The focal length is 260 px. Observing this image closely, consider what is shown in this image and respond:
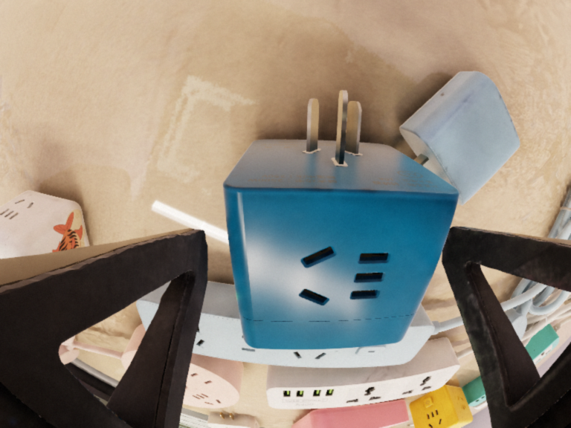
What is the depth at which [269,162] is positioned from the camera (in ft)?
0.234

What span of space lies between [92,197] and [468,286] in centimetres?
18.2

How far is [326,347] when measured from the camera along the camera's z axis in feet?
0.254

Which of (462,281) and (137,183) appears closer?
(462,281)

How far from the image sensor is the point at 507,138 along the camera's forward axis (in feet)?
0.244

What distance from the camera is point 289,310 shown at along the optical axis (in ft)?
0.225

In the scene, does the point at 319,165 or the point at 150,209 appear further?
the point at 150,209

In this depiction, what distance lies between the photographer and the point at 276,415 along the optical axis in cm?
25.0

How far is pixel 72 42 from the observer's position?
0.079 m

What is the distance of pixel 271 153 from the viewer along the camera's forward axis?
0.267 feet

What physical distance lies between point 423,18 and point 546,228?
18.1 centimetres

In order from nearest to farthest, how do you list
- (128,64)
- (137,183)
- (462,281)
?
1. (462,281)
2. (128,64)
3. (137,183)

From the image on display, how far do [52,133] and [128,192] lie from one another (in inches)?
2.68

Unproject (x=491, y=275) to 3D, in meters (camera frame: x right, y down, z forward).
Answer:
(0.153, 0.046, 0.143)

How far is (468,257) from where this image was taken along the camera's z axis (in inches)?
2.53

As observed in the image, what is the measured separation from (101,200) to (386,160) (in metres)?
0.146

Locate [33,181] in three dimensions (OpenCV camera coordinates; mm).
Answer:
(-176, -22, 114)
